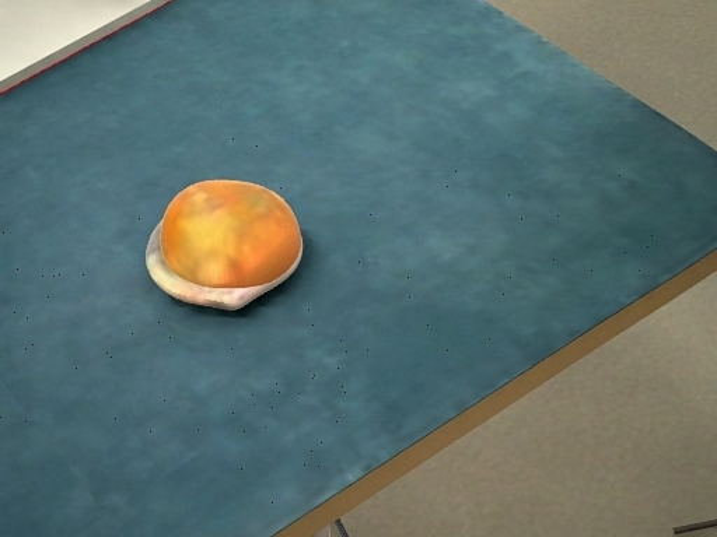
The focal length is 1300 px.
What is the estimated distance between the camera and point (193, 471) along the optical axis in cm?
67.0

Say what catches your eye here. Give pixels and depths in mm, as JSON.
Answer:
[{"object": "orange brown bun", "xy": [210, 221], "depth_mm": 733}]

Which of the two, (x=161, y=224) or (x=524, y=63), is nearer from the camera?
(x=161, y=224)

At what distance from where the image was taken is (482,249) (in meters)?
0.770

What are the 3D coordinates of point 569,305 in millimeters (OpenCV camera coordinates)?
(119, 21, 733)

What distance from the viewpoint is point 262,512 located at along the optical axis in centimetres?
64.9

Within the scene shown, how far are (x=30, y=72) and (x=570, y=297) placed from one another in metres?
0.429

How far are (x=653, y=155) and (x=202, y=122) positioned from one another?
29.8 cm

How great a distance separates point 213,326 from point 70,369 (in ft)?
0.273

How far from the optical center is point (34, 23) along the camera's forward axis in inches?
37.66

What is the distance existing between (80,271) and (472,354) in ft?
0.802

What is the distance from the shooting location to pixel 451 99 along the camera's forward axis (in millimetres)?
873

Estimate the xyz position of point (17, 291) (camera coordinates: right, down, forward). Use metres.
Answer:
(-0.203, 0.014, 0.774)

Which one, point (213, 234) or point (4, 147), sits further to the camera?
point (4, 147)

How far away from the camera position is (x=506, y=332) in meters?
0.722

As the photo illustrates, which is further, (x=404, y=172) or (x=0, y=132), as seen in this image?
(x=0, y=132)

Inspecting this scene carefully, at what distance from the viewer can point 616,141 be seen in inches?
32.67

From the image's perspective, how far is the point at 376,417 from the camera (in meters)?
0.687
